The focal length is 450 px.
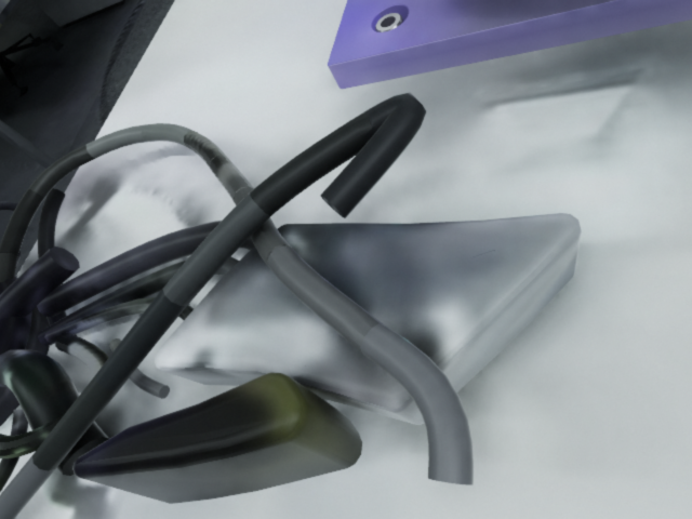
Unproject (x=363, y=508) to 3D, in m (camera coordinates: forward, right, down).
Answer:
(0.121, 0.005, 0.066)

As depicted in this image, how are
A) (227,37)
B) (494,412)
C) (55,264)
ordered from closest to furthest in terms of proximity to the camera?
(494,412), (55,264), (227,37)

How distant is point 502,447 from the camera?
11.5 cm

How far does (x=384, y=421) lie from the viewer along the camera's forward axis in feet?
0.43

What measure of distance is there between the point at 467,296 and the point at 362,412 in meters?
0.05

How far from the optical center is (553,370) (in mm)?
119

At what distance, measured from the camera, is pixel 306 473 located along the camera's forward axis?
12.5cm

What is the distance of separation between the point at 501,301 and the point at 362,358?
0.115 ft

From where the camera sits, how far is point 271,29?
10.54 inches

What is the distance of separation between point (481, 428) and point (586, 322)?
0.130ft

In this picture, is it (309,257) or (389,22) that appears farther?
(389,22)

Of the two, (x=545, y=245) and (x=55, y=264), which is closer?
(x=545, y=245)

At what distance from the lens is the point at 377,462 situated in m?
0.12

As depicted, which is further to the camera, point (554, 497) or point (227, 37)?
point (227, 37)

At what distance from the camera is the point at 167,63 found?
0.995 feet

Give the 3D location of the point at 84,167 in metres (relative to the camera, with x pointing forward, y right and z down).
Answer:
(0.279, -0.160, -0.057)

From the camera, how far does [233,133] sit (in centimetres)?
23.2

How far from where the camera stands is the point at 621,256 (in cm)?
12.5

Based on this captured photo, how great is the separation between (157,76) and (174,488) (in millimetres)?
264

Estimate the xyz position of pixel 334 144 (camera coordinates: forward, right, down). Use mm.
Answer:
(121, -3, -31)

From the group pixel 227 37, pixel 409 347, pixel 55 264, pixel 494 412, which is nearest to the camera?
pixel 409 347

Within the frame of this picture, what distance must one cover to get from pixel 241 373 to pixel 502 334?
0.07 meters

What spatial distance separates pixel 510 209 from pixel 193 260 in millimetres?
99
